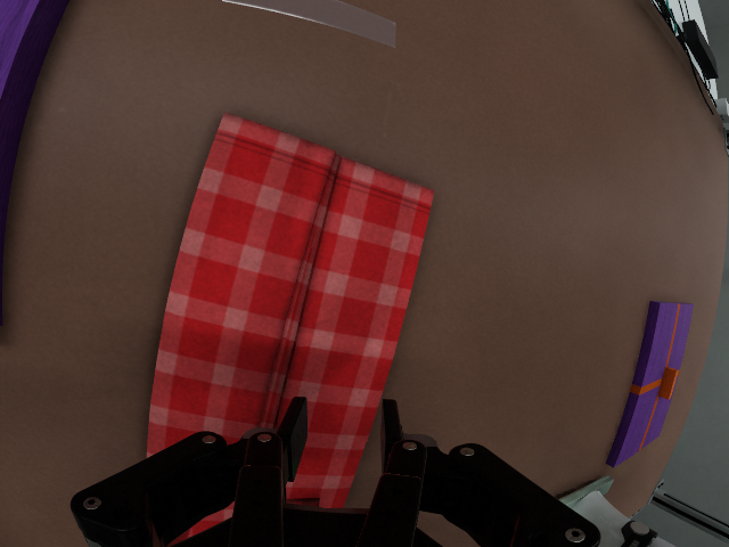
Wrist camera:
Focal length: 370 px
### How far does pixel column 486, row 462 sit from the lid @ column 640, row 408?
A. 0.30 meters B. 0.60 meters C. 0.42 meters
B. 0.60 meters

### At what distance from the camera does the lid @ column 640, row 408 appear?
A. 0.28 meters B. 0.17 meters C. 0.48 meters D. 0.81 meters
C. 0.48 meters

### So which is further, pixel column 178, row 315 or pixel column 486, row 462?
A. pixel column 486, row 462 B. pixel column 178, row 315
B. pixel column 178, row 315

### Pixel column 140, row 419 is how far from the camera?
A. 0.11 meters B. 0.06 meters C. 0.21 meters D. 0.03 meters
C. 0.21 meters

